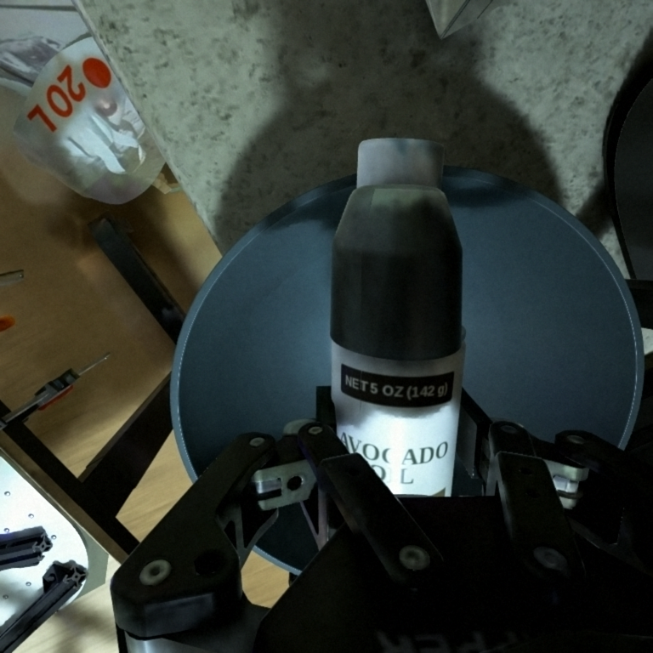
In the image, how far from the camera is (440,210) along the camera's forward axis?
0.394ft

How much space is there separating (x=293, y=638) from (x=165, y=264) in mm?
1243

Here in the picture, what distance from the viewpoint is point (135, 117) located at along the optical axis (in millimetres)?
861

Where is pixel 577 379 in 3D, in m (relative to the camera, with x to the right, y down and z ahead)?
(0.184, 0.039, 0.274)

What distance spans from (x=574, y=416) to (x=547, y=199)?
0.169m

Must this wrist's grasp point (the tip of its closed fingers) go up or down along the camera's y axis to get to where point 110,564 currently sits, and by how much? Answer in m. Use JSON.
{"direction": "down", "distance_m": 0.284}

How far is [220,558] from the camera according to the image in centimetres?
7.4

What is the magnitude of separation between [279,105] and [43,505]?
53.4cm

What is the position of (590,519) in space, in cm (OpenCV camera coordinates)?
(8.1, 5.9, 11.5)

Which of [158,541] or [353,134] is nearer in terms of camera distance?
[158,541]

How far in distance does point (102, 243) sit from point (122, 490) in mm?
749

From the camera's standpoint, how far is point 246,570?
152.4cm

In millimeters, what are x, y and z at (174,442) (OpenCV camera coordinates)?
(-547, 419, 1349)

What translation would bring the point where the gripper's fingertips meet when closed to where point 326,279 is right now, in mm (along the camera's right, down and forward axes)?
(-28, -76, 148)

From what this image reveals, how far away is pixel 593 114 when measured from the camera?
310mm

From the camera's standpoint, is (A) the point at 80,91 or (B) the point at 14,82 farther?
(B) the point at 14,82

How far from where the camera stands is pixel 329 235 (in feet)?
0.902

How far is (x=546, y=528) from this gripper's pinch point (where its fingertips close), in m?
0.097

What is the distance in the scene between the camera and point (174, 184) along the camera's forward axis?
1110mm

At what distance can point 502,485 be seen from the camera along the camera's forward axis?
91 mm

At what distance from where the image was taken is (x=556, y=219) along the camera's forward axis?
208 millimetres

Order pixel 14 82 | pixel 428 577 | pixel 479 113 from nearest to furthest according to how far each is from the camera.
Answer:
pixel 428 577 → pixel 479 113 → pixel 14 82

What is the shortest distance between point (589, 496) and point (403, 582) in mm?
91

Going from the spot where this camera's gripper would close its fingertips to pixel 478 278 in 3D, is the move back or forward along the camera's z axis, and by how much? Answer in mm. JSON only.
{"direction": "forward", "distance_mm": 133}

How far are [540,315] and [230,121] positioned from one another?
288 millimetres

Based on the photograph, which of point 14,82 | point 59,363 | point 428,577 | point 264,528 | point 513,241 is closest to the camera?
point 428,577

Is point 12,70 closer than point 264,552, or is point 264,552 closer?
point 264,552
